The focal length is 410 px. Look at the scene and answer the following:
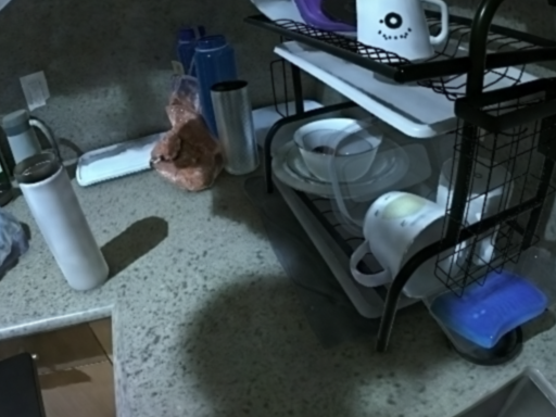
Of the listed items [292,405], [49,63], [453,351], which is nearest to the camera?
[292,405]

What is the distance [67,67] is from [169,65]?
269mm

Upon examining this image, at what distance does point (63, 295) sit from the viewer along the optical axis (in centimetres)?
59.0

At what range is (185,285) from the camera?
1.971 feet

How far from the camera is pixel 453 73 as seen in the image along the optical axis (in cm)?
29.4

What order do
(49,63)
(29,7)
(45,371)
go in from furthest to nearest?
(49,63), (29,7), (45,371)

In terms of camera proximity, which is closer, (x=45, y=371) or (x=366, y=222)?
(x=366, y=222)

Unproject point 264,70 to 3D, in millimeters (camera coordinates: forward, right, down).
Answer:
(1074, -36, -379)

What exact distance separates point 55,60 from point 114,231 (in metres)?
0.505

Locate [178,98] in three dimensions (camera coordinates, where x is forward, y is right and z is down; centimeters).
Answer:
(82.3, -21.0, -23.2)

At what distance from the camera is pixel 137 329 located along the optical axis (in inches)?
20.92

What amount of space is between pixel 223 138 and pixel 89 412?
0.657 meters

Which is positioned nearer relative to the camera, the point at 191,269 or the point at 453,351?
the point at 453,351

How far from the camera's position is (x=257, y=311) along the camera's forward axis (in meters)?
0.548

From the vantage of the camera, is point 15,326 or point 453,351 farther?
point 15,326

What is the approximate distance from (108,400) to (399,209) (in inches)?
27.11

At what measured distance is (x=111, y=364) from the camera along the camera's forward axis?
0.679 metres

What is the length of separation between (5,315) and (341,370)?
1.734 ft

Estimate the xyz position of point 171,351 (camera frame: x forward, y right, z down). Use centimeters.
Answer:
(49.9, -13.8, 18.8)

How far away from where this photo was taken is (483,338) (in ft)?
1.184

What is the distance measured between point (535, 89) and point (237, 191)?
58.6 cm

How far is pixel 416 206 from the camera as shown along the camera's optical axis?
43.6 centimetres

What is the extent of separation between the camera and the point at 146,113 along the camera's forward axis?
1.029m
